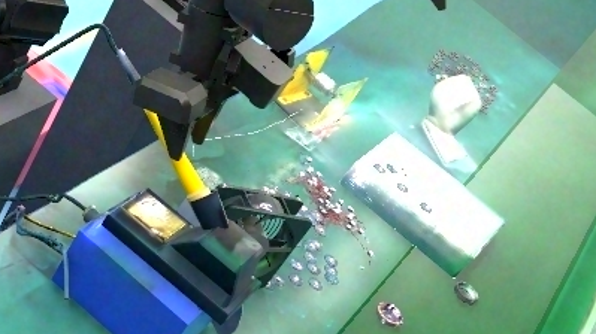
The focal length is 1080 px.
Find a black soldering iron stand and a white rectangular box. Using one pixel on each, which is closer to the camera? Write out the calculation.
Black soldering iron stand: pixel (169, 240), depth ≈ 113.4 cm
White rectangular box: pixel (469, 233), depth ≈ 162.3 cm
Comparison: 113.4 < 162.3
Closer to the camera: black soldering iron stand
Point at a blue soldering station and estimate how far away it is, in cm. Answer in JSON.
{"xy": [163, 330], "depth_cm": 111.7}
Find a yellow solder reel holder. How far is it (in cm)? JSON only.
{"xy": [292, 103], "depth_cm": 170.1}
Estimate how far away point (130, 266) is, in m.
1.11
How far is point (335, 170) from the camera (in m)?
1.63
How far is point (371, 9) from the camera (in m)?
2.13
